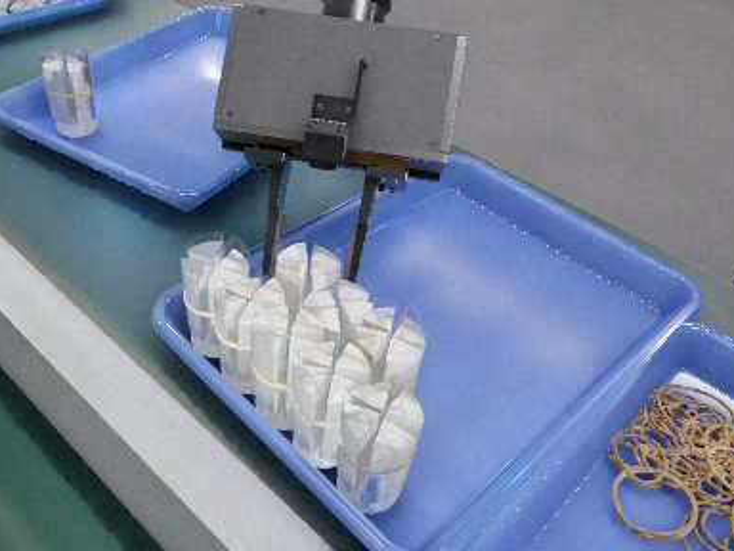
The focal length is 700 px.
**Question:** Estimate the distance between the camera and the point at (211, 442). Answer in cm.
**Answer:** ~41.4cm.

**Question:** Find the depth of the point at (404, 171). Answer in cm.
**Answer:** ~43.8cm.

**Question:** In terms of distance to the camera, which is greater: the point at (366, 268) or the point at (216, 425)?
**Answer:** The point at (366, 268).

**Question:** How far off is the point at (450, 492) from whoever took this picture? Answer in cm.
**Answer:** ~40.7cm.

